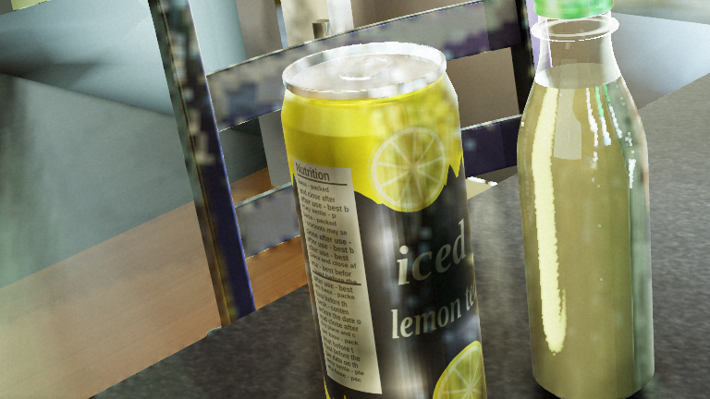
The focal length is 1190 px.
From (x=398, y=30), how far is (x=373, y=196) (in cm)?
79.7

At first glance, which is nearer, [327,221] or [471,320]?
[327,221]

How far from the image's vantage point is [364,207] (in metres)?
0.386

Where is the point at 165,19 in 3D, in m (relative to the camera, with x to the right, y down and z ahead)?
(-0.162, -0.154, 1.020)

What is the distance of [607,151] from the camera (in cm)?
41.9

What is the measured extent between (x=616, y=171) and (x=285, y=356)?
0.181m

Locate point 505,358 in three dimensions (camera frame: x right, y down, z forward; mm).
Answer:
(63, 67, 503)

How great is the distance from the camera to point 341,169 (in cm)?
38.3

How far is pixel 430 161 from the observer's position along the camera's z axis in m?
0.386

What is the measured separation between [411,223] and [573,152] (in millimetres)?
70

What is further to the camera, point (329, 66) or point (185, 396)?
point (185, 396)

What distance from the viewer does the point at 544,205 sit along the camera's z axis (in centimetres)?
43.2

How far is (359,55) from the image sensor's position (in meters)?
0.419

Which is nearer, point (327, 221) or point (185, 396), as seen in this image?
point (327, 221)

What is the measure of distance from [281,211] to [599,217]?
722 millimetres

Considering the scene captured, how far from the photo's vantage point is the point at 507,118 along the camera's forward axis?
123.8 centimetres

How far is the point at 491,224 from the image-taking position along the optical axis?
2.056ft
